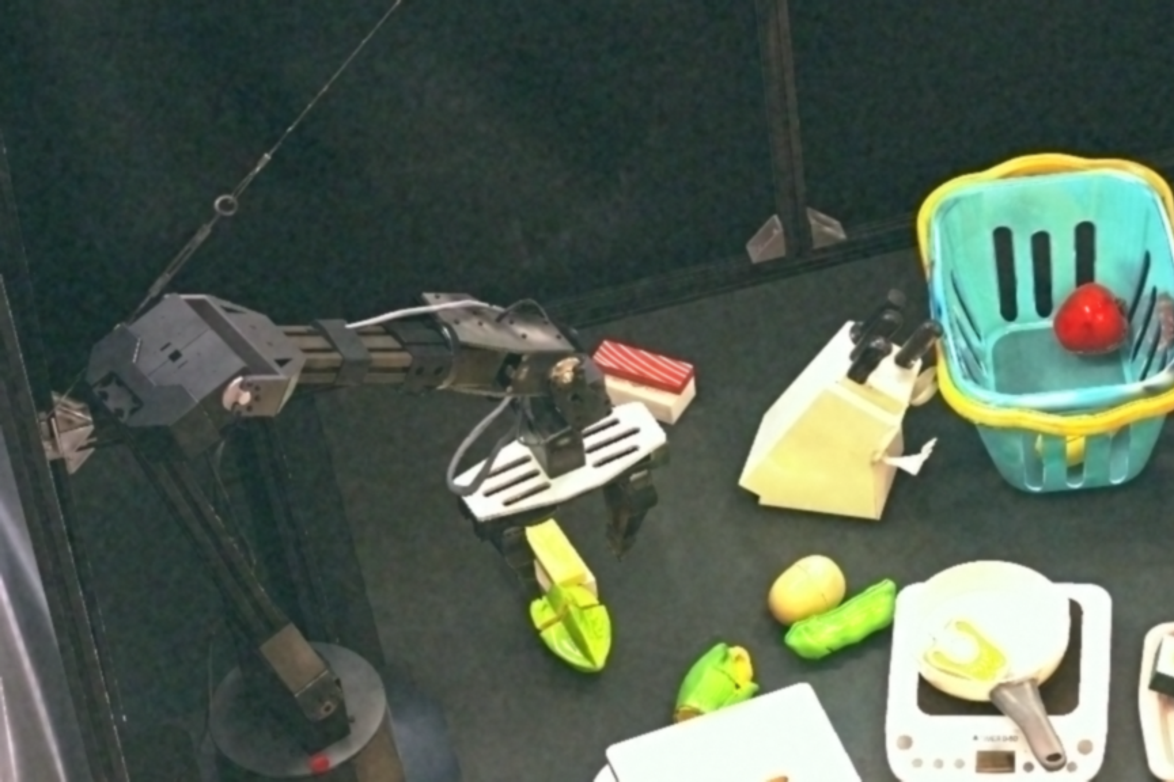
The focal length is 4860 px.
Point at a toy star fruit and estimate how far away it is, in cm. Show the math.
Pixel: (559, 598)
Endpoints: (531, 614), (586, 589)
Apparent size = sqrt((586 - 531)**2 + (614 - 589)**2) = 60 px
True size ~ 4.5 cm
Distance from the camera = focal length * true size / apparent size = 4860 * 4.5 / 60 = 364.5 cm
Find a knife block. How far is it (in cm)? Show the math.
Pixel: (813, 418)
Endpoints: (774, 401), (903, 446)
Apparent size = sqrt((903 - 774)**2 + (446 - 401)**2) = 137 px
True size ~ 10.2 cm
Distance from the camera = focal length * true size / apparent size = 4860 * 10.2 / 137 = 361.8 cm
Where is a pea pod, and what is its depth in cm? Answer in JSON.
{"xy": [824, 636], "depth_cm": 348.2}
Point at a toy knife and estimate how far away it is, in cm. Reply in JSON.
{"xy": [856, 384], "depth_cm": 350.5}
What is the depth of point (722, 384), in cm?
371.1
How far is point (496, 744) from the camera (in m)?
3.469
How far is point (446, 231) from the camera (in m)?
3.697
